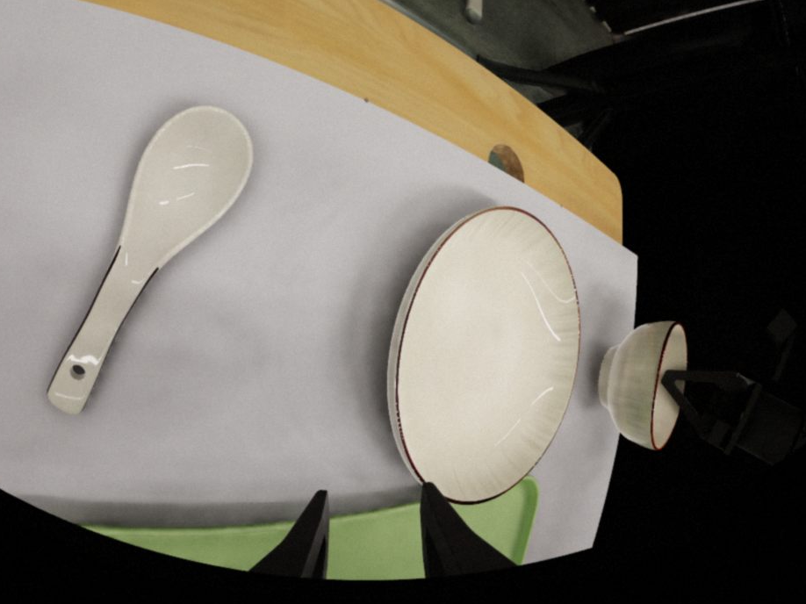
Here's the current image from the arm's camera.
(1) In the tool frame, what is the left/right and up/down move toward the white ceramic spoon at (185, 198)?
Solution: 78 millimeters to the left and 88 millimeters up
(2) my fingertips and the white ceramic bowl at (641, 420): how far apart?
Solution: 271 millimeters
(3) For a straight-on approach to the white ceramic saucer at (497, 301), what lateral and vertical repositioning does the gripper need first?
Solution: 82 millimeters to the right and 10 millimeters up
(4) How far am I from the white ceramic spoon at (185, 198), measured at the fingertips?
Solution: 136 millimeters
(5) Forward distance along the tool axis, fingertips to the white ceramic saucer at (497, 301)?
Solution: 151 millimeters
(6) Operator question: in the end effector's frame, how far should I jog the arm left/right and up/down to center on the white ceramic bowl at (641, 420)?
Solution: 219 millimeters to the right and 89 millimeters down
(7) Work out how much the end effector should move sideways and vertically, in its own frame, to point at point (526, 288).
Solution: 109 millimeters to the right and 12 millimeters up
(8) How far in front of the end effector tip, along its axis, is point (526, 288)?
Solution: 171 millimeters
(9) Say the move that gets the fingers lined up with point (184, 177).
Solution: 78 millimeters to the left and 97 millimeters up
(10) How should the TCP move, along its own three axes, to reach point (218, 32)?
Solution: 82 millimeters to the left, 172 millimeters up and 125 millimeters forward
